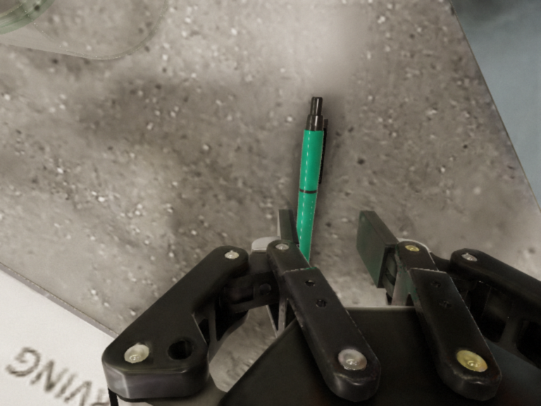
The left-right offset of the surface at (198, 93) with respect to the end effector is 7 cm left.
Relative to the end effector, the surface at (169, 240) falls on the left.
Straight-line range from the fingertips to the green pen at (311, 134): 5 cm.
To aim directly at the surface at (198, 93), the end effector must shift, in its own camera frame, up.
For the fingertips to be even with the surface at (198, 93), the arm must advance 5 cm.
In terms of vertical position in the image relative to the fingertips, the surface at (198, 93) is further up.
